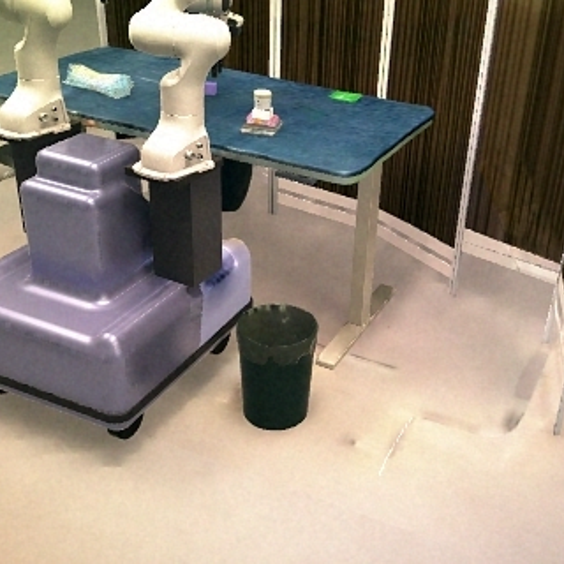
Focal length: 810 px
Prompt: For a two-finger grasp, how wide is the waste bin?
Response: 0.21 metres or so.

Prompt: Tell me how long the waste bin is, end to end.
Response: Roughly 0.37 metres.

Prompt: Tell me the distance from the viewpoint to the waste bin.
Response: Somewhere near 2.34 metres.

